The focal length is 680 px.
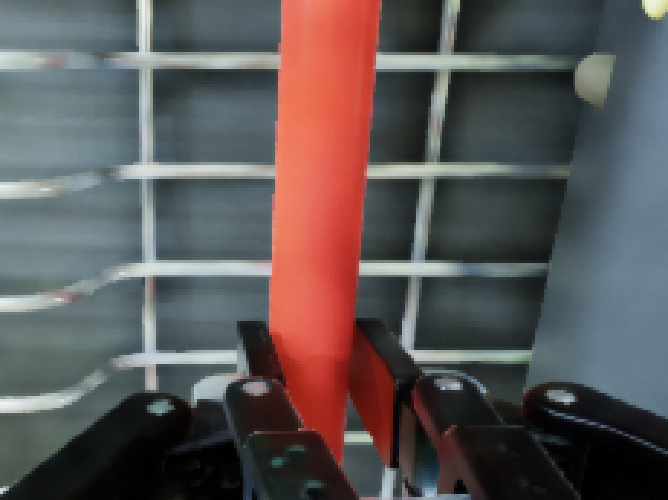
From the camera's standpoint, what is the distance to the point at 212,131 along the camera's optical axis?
0.705 feet

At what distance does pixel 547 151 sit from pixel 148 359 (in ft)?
0.468

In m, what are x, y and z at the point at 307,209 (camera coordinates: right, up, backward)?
(-0.007, 0.009, -0.153)

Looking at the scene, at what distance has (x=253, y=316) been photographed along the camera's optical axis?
0.770ft

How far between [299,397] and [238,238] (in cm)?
7.6

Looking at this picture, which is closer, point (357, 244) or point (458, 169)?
point (357, 244)

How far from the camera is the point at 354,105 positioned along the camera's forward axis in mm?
150

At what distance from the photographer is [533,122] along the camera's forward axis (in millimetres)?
234

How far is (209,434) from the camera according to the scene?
11.7cm

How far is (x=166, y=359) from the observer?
21.1cm

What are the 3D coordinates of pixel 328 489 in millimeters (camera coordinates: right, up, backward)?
(-1, -32, -89)

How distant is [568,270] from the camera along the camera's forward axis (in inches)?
8.49

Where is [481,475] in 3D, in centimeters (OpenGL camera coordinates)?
(2.0, -3.1, -9.7)

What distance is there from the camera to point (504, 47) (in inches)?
8.87

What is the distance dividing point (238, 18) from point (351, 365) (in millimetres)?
109

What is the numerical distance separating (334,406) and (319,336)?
0.066 feet

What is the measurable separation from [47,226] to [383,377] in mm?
128

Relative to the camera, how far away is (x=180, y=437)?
111 mm

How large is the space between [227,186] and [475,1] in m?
0.090
